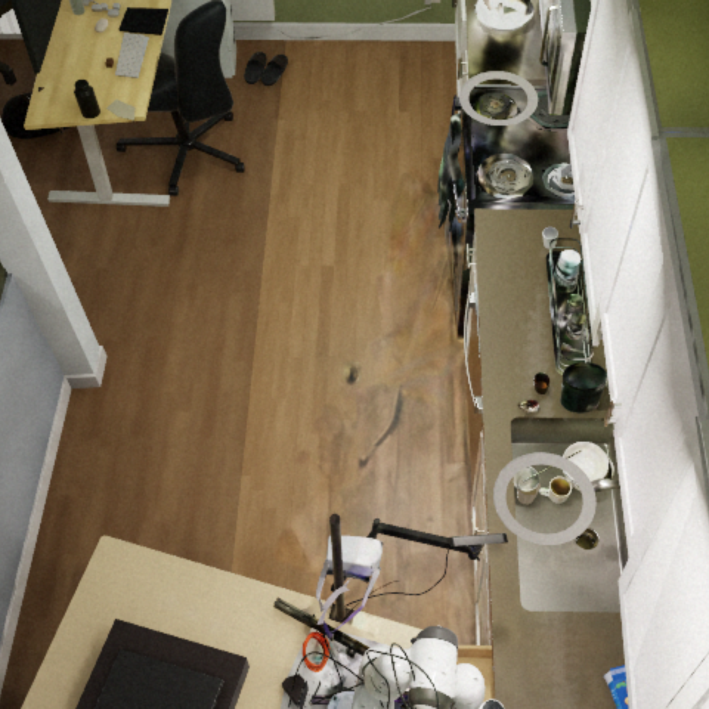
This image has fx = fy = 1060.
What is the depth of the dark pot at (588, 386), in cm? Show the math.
Real size ≈ 18.6 cm
Opposite edges: (579, 413), (586, 362)
Size in pixels = √((586 − 579)² + (413 − 362)²) = 51 px
Distance = focal length × real size ÷ size in pixels = 1060 × 18.6 ÷ 51 = 386.6 cm
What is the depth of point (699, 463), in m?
2.16
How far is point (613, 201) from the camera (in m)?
3.15
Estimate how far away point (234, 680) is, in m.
3.22
